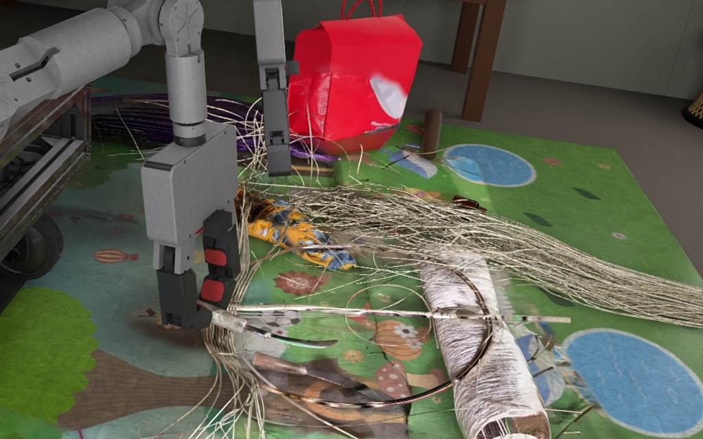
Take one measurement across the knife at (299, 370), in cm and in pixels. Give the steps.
True span: about 21.0 cm
Endpoints: (253, 358), (375, 392)
Span in pixels = sqrt((375 - 253)^2 + (392 - 358)^2) = 127 px
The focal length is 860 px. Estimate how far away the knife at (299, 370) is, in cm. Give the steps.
Depth = focal length * true span / span in pixels = 860 * 21.0 / 127 = 142.2 cm
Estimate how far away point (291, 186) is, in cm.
213.0
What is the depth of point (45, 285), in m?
1.577
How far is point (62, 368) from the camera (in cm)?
136.5
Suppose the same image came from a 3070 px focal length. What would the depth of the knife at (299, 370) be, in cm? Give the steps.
Depth = focal length * true span / span in pixels = 3070 * 21.0 / 127 = 507.6 cm
